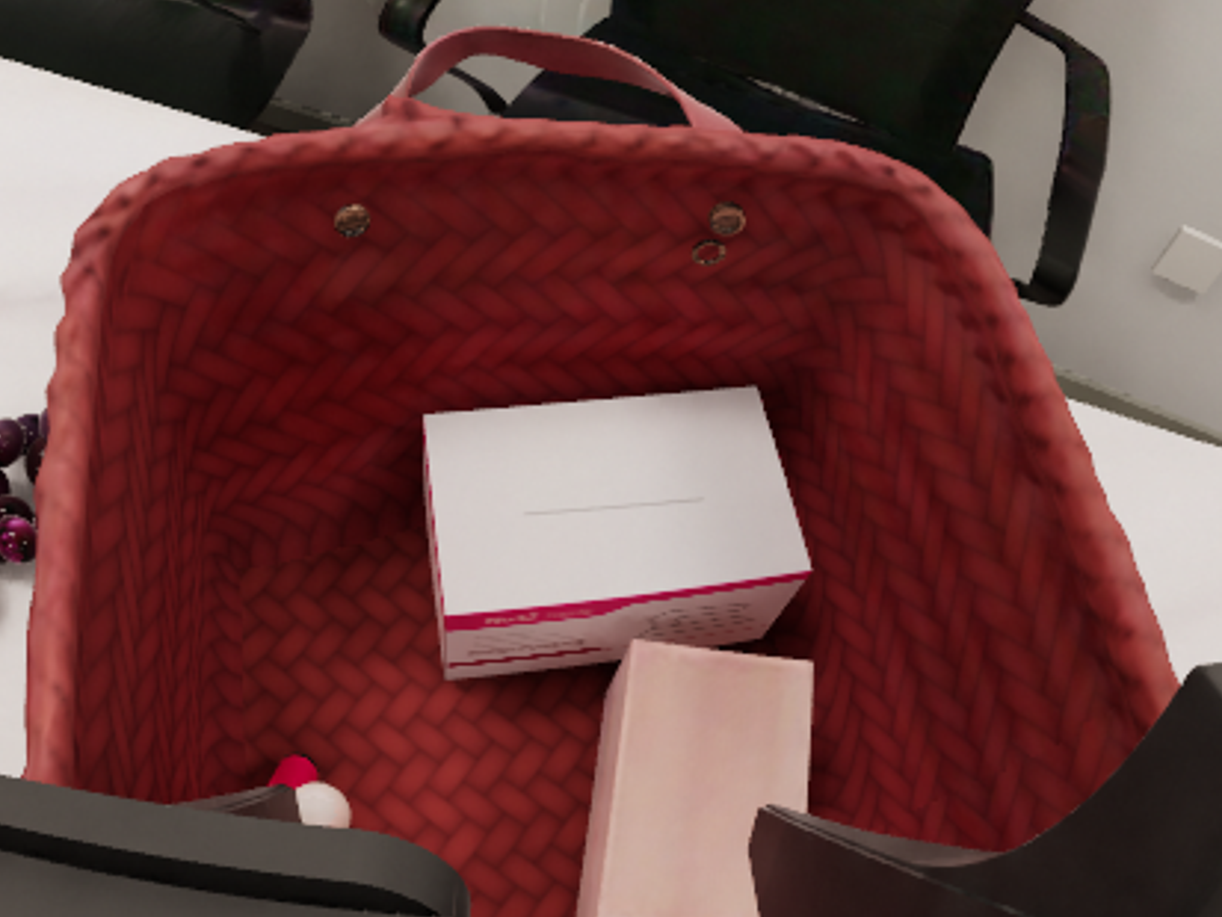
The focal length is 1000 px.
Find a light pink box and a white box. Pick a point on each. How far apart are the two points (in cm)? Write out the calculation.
Light pink box: pixel (637, 885), depth ≈ 26.3 cm
White box: pixel (578, 548), depth ≈ 32.1 cm
Gap in the image plane ≈ 9.3 cm
Depth gap = 32.1 - 26.3 = 5.8 cm
Straight-line distance = √(gap in the image plane² + depth gap²) = √(9.3² + 5.8²) = 11.0 cm
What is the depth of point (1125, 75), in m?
1.006
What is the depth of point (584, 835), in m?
0.323
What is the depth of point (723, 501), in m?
0.337
